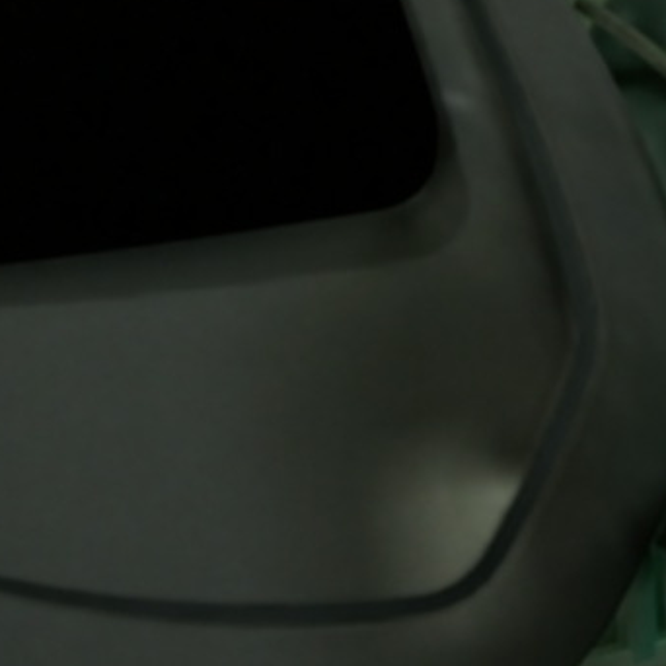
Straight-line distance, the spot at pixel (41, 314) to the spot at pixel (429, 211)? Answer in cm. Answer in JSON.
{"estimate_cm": 6.3}
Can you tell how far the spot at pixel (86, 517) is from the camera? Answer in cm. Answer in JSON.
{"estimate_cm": 7.3}
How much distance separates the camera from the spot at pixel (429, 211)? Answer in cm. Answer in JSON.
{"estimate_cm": 7.9}
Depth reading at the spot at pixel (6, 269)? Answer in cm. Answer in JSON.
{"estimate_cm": 8.7}
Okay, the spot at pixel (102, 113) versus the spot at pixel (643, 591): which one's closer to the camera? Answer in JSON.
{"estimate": "spot at pixel (102, 113)"}
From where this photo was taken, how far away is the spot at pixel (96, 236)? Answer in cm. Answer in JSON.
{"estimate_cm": 7.8}
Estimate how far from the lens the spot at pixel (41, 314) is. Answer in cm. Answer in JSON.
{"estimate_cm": 8.3}
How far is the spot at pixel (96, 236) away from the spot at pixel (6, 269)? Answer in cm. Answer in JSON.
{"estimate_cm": 2.4}
